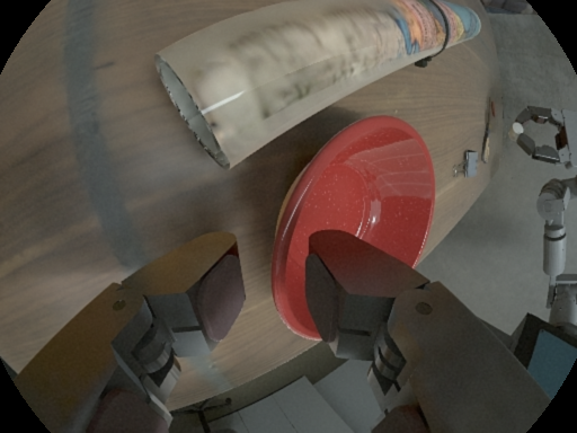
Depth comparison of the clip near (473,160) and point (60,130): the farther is the clip near (473,160).
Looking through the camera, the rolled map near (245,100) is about 7 cm away.
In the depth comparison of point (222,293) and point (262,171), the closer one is point (222,293).
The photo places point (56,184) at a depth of 7 cm.
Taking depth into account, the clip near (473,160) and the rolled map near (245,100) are 46 cm apart.
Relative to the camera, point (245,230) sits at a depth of 14 cm.
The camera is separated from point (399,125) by 11 cm.
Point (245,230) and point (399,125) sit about 12 cm from each other.
